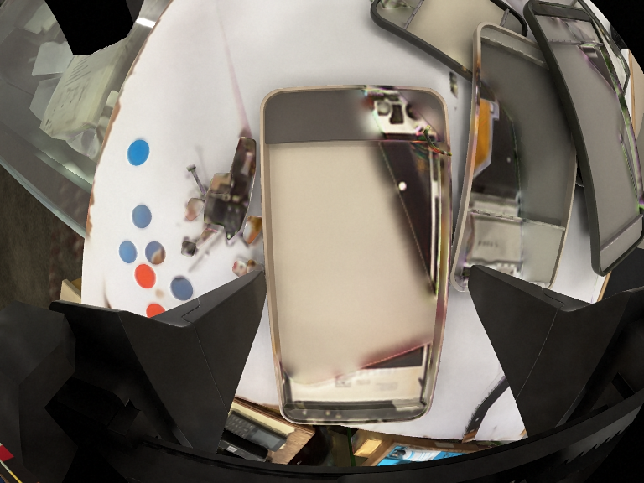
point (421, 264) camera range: 0.116 m
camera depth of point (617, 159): 0.098 m
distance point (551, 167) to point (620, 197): 0.063 m
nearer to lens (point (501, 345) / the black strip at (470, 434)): point (501, 345)
